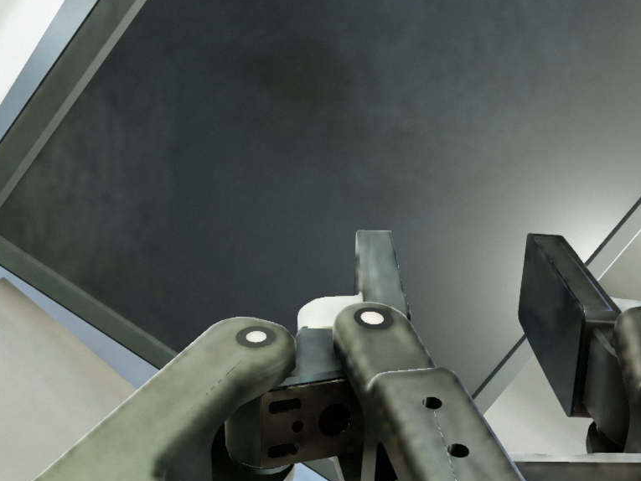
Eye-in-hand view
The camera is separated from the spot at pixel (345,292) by 19.4 inches.
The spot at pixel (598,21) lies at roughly 18.2 inches from the camera.
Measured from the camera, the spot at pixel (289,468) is 5.0 inches away.
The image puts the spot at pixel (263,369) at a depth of 4.4 inches.
